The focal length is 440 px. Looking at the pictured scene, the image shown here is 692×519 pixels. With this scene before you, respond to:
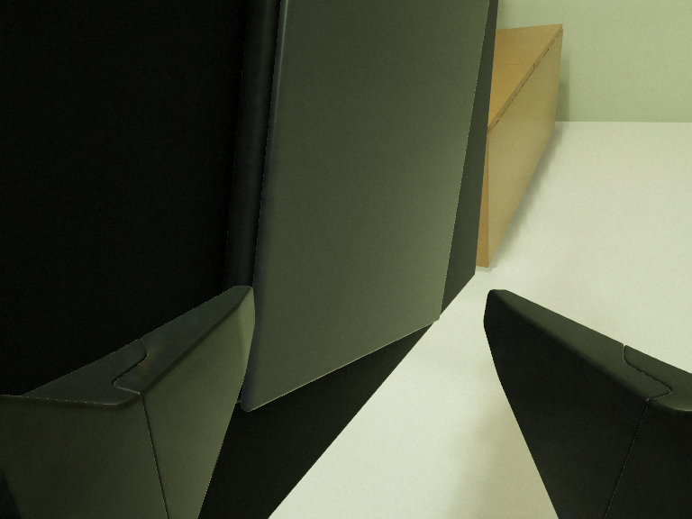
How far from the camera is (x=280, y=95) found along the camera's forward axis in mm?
161

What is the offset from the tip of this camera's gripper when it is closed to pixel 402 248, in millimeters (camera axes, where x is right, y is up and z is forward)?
(29, 19, 167)

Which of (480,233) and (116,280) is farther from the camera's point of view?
(480,233)

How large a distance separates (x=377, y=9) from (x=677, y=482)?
0.689 feet

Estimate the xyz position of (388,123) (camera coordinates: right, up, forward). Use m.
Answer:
(0.023, 0.072, 0.234)

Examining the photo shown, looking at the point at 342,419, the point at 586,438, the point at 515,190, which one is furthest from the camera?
the point at 515,190

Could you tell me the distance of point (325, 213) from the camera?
19.8 centimetres

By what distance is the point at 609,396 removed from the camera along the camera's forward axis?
66mm

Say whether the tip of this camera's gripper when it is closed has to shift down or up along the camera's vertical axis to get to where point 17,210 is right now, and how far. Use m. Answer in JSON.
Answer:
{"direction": "up", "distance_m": 0.025}

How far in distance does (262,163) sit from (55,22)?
0.074m

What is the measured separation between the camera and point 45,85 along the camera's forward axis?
11.6 centimetres

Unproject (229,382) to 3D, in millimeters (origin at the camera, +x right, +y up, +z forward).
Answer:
(-24, -25, 90)

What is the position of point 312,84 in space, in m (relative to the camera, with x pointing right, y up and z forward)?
(-0.013, 0.069, 0.174)

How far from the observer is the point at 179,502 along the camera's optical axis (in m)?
0.072

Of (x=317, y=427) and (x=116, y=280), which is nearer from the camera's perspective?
(x=116, y=280)

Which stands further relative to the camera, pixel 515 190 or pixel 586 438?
pixel 515 190

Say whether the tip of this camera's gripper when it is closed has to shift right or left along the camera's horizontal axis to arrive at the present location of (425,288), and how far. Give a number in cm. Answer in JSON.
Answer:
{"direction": "right", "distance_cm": 5.3}

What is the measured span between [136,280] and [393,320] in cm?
17.3

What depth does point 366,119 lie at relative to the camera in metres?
0.214

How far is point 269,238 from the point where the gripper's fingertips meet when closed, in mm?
71

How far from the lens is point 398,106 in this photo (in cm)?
24.0

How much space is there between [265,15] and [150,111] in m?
0.056

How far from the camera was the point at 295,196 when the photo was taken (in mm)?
178

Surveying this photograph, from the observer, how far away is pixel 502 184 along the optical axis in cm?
134.9

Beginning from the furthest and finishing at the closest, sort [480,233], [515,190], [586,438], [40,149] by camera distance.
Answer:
[515,190]
[480,233]
[40,149]
[586,438]

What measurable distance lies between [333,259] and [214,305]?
0.396 ft

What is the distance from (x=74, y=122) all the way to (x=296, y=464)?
21.3 centimetres
